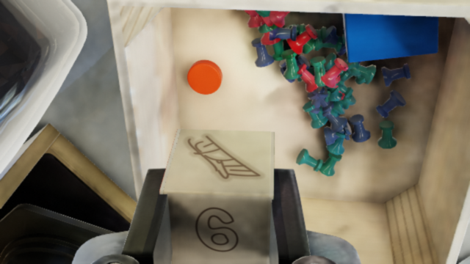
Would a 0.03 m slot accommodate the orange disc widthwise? Yes.
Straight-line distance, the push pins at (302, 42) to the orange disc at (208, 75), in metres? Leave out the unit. 0.047
